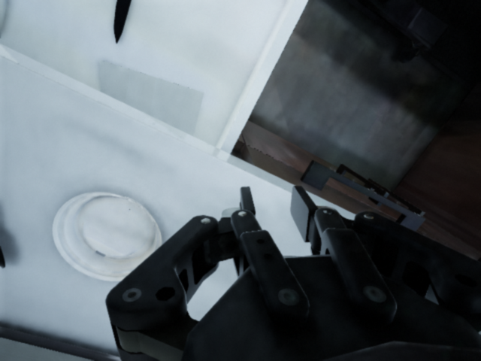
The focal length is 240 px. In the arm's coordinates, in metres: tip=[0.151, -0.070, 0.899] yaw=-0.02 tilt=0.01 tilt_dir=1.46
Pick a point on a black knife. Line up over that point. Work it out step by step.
Black knife: at (122, 9)
Spot straight below the gripper: (232, 107)
Error right in the picture ≈ -0.153 m
Error up in the picture ≈ 0.161 m
Picture right, in the arm's axes = (cos(yaw), sin(yaw)) = (cos(-0.02), sin(-0.02)) = (1.000, -0.020)
Picture up, in the arm's axes = (-sin(yaw), cos(yaw)) = (0.020, 1.000)
Move = error right · picture right + error up · picture up = -0.153 · (1.000, -0.020) + 0.161 · (0.020, 1.000) = (-0.150, 0.164) m
New position = tip + move = (0.151, -0.070) + (-0.150, 0.164) = (0.001, 0.094) m
Distance to move = √((-0.150)² + 0.164²) = 0.222 m
Already lined up (within 0.02 m)? 0.222 ≥ 0.02, so no
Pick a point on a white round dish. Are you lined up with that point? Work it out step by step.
White round dish: at (95, 236)
Spot straight below the gripper: (232, 107)
Error right in the picture ≈ -0.156 m
Error up in the picture ≈ -0.061 m
Picture right, in the arm's axes = (cos(yaw), sin(yaw)) = (cos(-0.02), sin(-0.02)) = (1.000, -0.020)
Picture up, in the arm's axes = (-sin(yaw), cos(yaw)) = (0.020, 1.000)
Move = error right · picture right + error up · picture up = -0.156 · (1.000, -0.020) + (-0.061) · (0.020, 1.000) = (-0.157, -0.058) m
New position = tip + move = (0.151, -0.070) + (-0.157, -0.058) = (-0.006, -0.128) m
Distance to move = √((-0.157)² + (-0.058)²) = 0.167 m
Lined up (within 0.02 m)? 0.167 ≥ 0.02, so no
